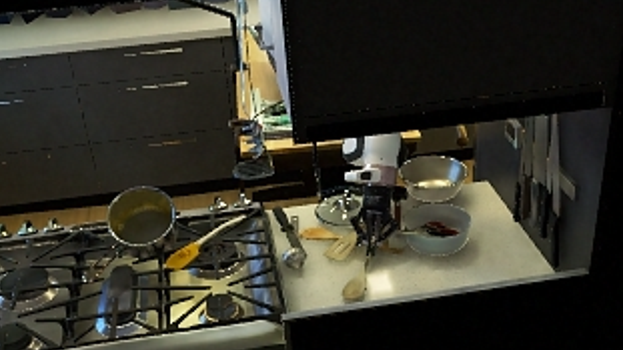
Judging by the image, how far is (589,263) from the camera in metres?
1.719

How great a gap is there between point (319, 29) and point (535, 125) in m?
0.756

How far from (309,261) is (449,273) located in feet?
1.179

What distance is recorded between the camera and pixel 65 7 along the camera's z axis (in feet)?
4.298

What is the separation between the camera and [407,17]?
1.395 meters

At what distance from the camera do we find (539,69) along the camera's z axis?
1475mm

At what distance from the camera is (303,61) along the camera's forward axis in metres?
1.403

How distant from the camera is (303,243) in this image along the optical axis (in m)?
2.112

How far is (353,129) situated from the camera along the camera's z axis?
4.853 feet

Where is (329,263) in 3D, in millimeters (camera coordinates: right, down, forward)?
(47, 226, 2019)

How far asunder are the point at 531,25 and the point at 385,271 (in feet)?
2.519

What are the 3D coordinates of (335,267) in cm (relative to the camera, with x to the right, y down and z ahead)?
(6.2, 23.4, 200.1)

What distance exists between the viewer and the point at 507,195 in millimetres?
2190

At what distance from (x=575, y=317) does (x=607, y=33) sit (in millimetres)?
665
